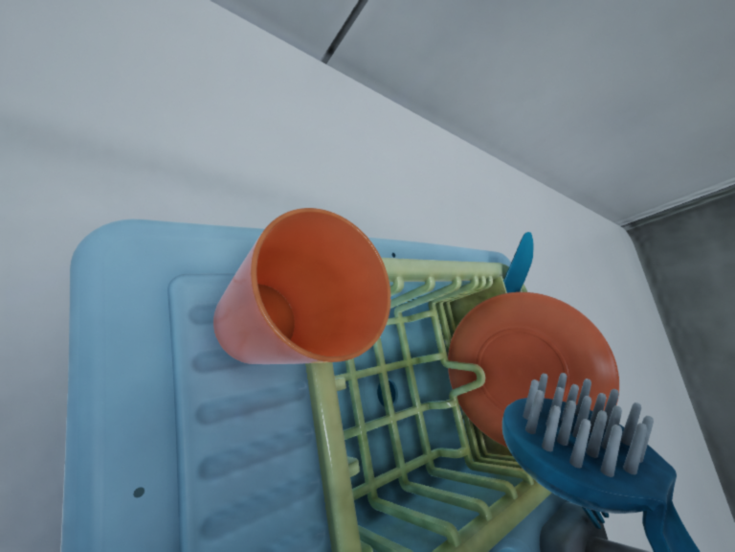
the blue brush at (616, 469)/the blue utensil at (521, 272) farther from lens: blue utensil
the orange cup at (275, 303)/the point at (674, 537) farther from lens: orange cup at (275, 303)
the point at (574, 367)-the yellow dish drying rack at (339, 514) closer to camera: yellow dish drying rack at (339, 514)
